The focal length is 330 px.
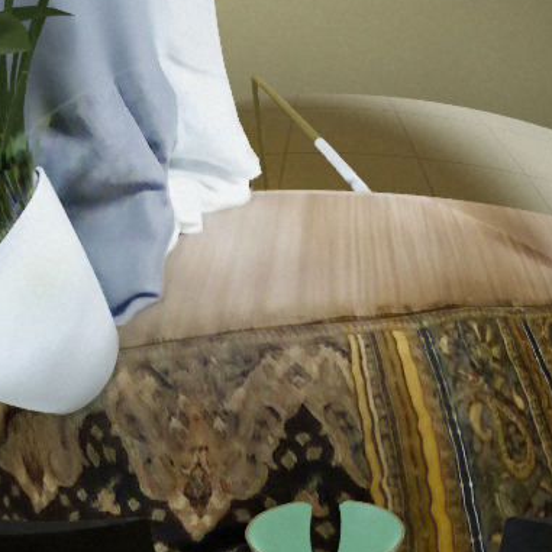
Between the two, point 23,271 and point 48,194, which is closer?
point 23,271

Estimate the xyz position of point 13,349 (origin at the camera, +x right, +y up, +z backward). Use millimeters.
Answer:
(-150, -33, -145)

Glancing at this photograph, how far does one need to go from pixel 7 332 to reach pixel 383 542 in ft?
0.764

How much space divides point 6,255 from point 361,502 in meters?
0.241

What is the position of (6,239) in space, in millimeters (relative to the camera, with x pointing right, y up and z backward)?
(-135, 24, -129)

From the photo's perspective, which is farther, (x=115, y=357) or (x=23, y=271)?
(x=115, y=357)

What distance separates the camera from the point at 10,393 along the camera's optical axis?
15.9 centimetres

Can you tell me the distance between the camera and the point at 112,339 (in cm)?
24.5

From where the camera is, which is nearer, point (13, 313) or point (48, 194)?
point (13, 313)

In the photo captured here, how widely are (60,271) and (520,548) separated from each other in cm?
23.4

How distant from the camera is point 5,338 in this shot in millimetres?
138

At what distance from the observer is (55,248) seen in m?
0.168

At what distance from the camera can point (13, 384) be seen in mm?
155

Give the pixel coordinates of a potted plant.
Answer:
(35, 300)

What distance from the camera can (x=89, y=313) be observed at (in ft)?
0.670

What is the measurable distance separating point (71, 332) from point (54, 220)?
0.229ft

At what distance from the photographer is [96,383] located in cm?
22.5

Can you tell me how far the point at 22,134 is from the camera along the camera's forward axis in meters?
0.144
